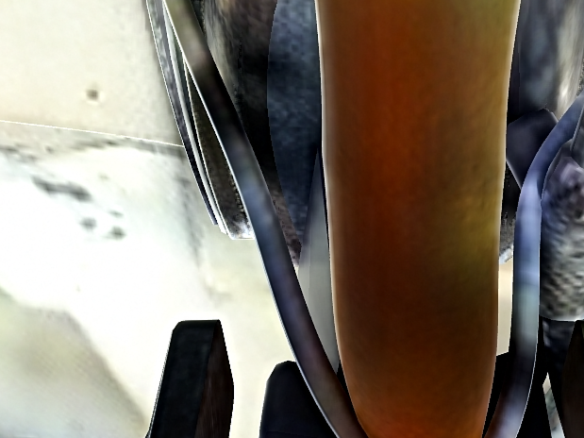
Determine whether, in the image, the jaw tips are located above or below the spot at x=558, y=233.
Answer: Below.
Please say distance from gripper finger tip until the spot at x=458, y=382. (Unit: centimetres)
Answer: ~2.5 centimetres.
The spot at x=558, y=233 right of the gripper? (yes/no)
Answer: Yes.
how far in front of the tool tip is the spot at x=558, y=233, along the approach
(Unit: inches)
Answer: ~1.9 inches.
